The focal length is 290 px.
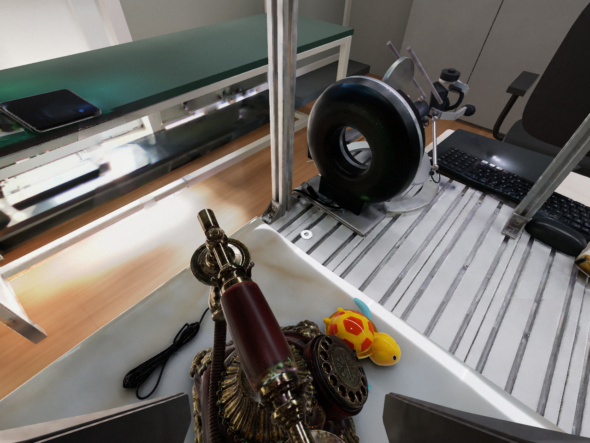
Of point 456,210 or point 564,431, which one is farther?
point 456,210

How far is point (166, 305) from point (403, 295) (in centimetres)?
40.3

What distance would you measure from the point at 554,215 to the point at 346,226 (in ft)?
1.46

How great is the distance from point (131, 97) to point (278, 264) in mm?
870

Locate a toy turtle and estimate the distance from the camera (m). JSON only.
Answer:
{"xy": [387, 352], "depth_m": 0.400}

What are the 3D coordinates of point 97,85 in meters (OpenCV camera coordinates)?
(-0.718, -0.494, 1.069)

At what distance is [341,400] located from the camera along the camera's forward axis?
30.6 cm

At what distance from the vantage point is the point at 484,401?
39.8 cm

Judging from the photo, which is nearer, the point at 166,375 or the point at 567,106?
the point at 166,375

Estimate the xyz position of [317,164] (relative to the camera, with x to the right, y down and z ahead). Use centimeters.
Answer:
(4.9, -12.3, 63.6)

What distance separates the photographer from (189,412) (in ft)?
0.32

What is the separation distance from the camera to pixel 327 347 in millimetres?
350

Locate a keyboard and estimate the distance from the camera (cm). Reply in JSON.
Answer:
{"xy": [507, 185], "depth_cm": 70.2}

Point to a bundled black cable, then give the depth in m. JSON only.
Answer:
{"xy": [148, 366], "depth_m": 0.402}

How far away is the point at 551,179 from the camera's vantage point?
542mm

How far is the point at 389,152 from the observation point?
49.5 cm

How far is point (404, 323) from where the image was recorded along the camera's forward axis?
47.1cm

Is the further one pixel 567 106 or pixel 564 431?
pixel 567 106

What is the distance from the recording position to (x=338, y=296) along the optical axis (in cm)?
50.1

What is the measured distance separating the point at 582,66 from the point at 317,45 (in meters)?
1.09

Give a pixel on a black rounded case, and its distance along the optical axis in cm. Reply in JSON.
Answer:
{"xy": [552, 230], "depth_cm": 58.2}
